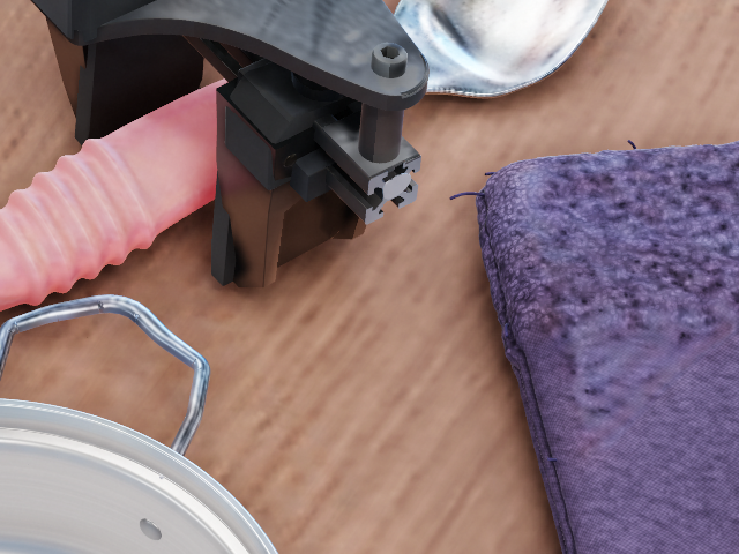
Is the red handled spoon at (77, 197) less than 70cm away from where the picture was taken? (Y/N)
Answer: Y.
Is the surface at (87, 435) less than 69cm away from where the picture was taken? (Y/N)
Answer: Y.
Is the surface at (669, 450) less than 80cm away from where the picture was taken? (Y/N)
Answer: Y.
